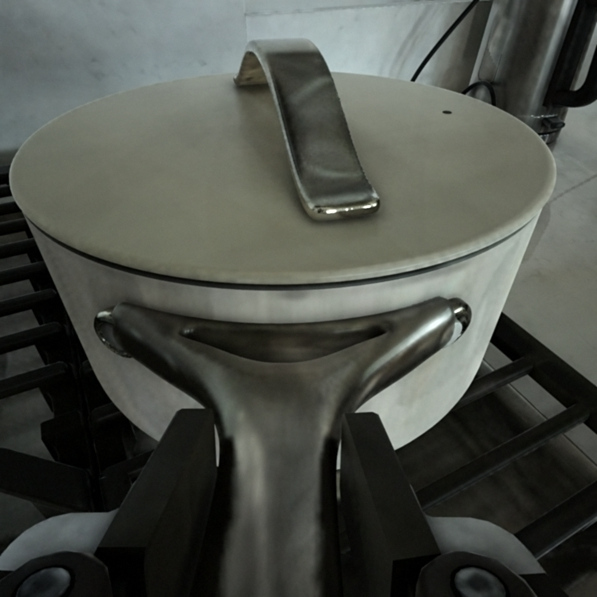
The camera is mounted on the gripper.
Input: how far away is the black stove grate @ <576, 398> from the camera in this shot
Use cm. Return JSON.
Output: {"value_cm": 23.0}
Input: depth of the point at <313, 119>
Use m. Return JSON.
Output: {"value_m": 0.139}
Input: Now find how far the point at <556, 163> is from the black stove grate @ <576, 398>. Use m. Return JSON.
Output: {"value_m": 0.451}
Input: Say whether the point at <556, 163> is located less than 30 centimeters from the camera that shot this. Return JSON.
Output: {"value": false}
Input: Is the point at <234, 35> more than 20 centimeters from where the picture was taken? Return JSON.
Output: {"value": true}
